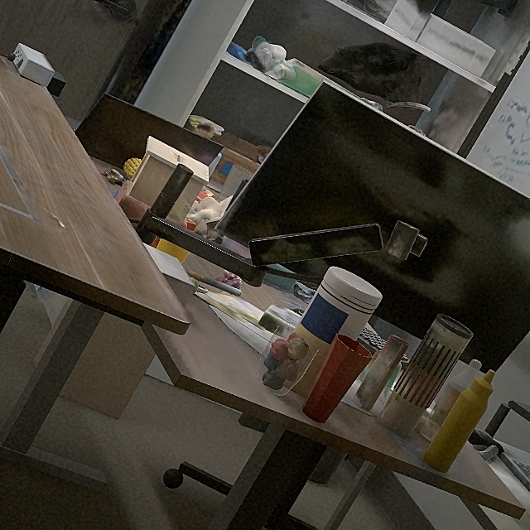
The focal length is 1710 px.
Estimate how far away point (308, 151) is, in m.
3.278
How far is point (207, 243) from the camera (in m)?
3.274
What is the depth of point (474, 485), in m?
3.202
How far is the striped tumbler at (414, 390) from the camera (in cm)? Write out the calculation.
Physical size: about 24.5 cm
Edges: (390, 431), (457, 321)
Apparent size = sqrt((457 - 390)^2 + (431 - 321)^2) = 129 px
Depth = focal length * physical size / apparent size = 1710 * 24.5 / 129 = 324.8 cm
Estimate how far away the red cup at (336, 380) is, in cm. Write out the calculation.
Physical size: about 16.3 cm
Edges: (316, 421), (356, 341)
Apparent size = sqrt((356 - 316)^2 + (421 - 341)^2) = 89 px
Depth = focal length * physical size / apparent size = 1710 * 16.3 / 89 = 313.2 cm
